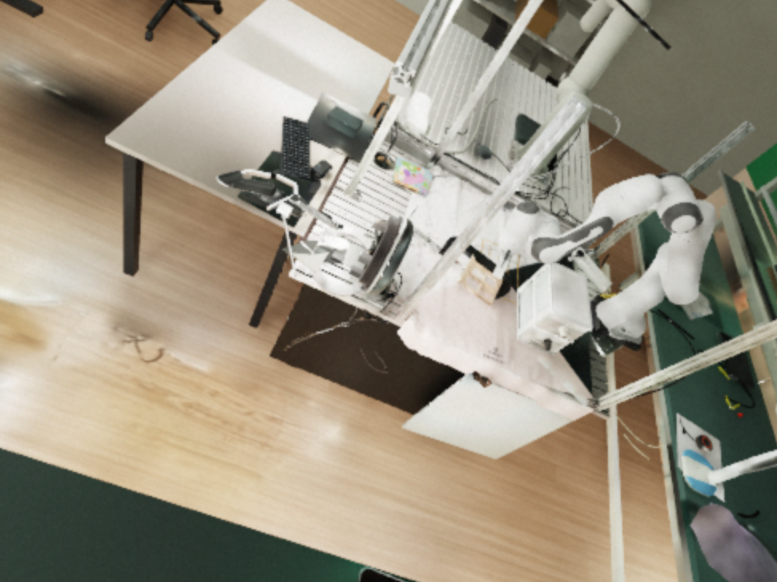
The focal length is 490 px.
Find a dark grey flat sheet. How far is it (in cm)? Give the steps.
Position in the image: (334, 142)
Edge pixels: (311, 113), (368, 141)
Size in the image = √((368 − 311)² + (141 − 113)²) = 64 px
True size ≈ 23.7 cm
Distance from the camera = focal length × true size / size in the image = 490 × 23.7 / 64 = 181.5 cm
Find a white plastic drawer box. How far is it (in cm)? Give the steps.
Position in the image: (548, 316)
Edge pixels: (516, 309), (589, 309)
Size in the image = 589 − 516 = 73 px
True size ≈ 26.0 cm
Distance from the camera = focal length × true size / size in the image = 490 × 26.0 / 73 = 174.5 cm
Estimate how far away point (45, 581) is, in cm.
84.2
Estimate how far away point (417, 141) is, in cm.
196.5
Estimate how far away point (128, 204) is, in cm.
164.7
